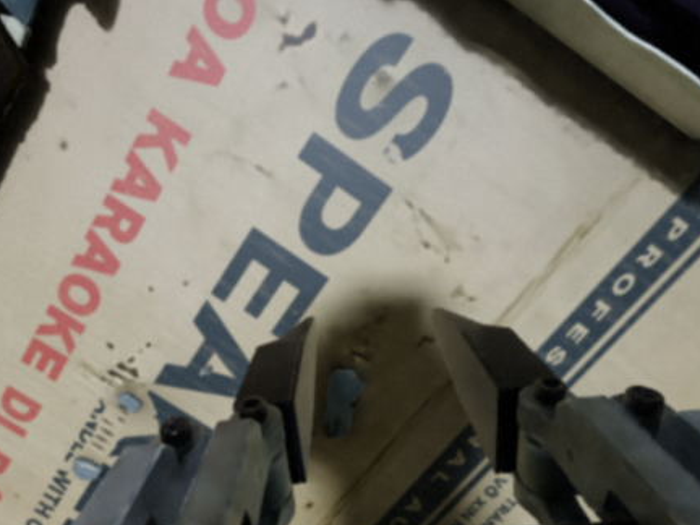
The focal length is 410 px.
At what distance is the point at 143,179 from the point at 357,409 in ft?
0.544

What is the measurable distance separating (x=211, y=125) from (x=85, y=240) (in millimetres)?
91

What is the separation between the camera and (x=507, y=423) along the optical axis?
0.081 m

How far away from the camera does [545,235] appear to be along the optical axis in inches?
8.10

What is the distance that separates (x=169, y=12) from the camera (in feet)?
0.610

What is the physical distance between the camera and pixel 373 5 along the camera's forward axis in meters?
0.186

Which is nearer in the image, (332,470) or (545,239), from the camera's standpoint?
(545,239)

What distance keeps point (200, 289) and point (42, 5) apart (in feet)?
0.483

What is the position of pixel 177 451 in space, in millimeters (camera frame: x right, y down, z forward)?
(-29, 32, 65)

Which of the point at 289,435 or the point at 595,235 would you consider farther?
the point at 595,235

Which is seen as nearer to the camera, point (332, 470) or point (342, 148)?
point (342, 148)

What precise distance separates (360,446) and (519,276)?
0.128 m

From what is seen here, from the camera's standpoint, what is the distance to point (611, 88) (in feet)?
0.632

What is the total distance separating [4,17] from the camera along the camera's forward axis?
6.59 inches

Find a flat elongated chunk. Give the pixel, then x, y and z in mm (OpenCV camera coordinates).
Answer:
(337, 407), at (-7, 80, 219)

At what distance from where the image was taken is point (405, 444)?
0.229 metres

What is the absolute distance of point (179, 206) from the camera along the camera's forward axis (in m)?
0.203

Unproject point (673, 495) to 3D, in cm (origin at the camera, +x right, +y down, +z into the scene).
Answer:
(3.4, 2.5, 4.4)
